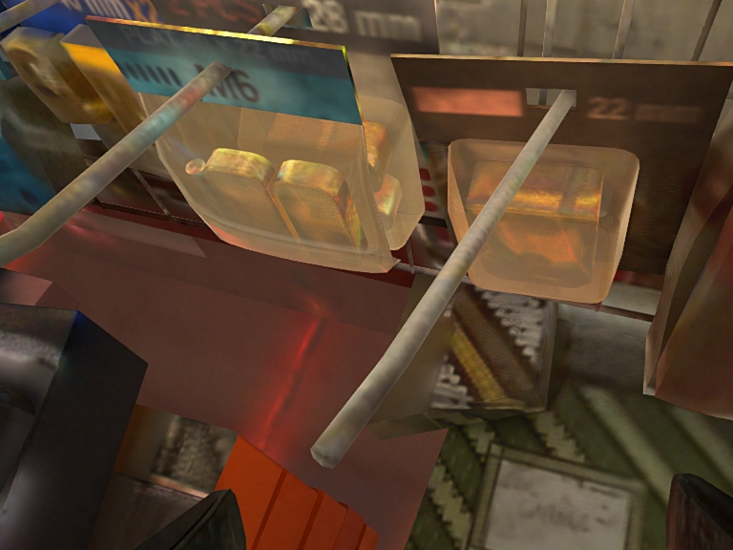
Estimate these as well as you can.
The gripper, to aim squarely at the wall hook @ (37, 226), must move in the image up.
To be in line with the wall hook @ (37, 226), the fingertips should slide 72 millimeters left.
Along its own axes, the gripper should go toward the surface at (509, 81) by 18 millimeters right and 60 millimeters up.
In the photo, the wire wall grid @ (200, 224) is found to the left of the gripper.
The displacement from the fingertips to the surface at (224, 60) in the end-effector frame is 55 millimeters left, 66 millimeters up and 83 millimeters forward.
